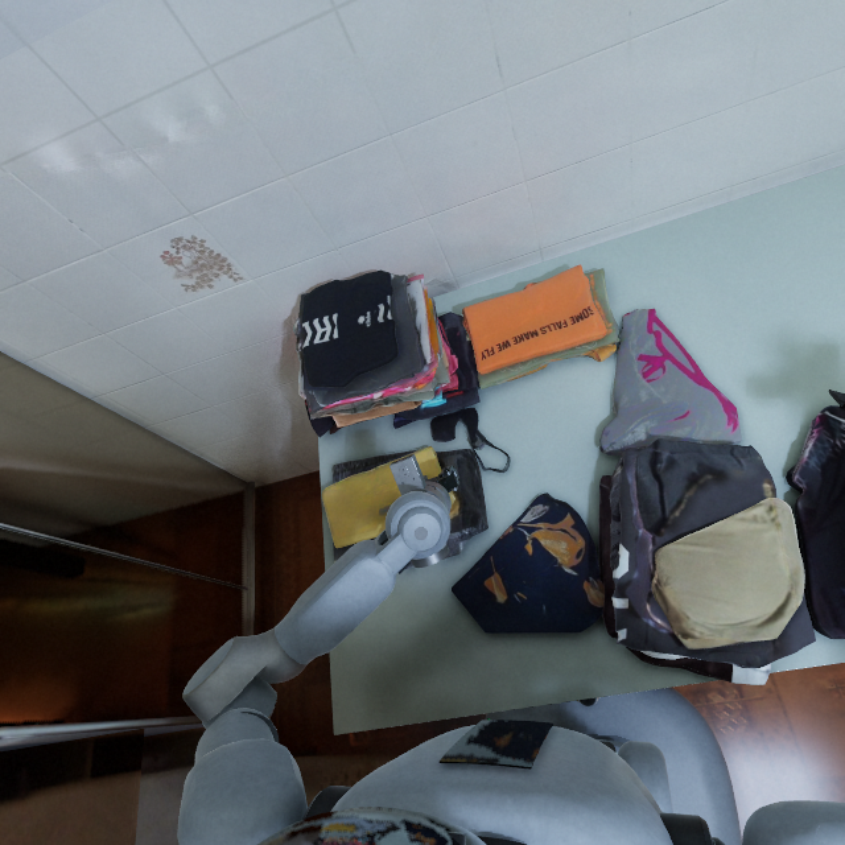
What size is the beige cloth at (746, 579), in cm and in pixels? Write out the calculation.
Physical size ≈ 20.3 cm
Opposite edges: (666, 616), (801, 554)
Apparent size = √((801 − 666)² + (616 − 554)²) = 149 px
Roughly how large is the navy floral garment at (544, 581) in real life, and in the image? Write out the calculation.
Physical size ≈ 23.6 cm
Opposite edges: (496, 633), (590, 534)
Apparent size = √((590 − 496)² + (633 − 534)²) = 137 px
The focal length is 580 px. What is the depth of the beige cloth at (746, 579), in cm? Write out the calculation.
Depth = focal length × physical size ÷ apparent size = 580 × 20.3 ÷ 149 = 79.0 cm
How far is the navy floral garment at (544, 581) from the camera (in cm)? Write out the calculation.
Depth = focal length × physical size ÷ apparent size = 580 × 23.6 ÷ 137 = 99.9 cm
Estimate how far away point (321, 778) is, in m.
1.715
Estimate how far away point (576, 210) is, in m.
1.177
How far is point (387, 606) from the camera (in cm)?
109.4
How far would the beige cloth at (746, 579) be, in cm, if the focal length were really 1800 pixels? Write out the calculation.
Depth = focal length × physical size ÷ apparent size = 1800 × 20.3 ÷ 149 = 245.2 cm
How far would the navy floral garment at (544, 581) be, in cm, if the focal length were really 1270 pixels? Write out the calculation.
Depth = focal length × physical size ÷ apparent size = 1270 × 23.6 ÷ 137 = 218.8 cm
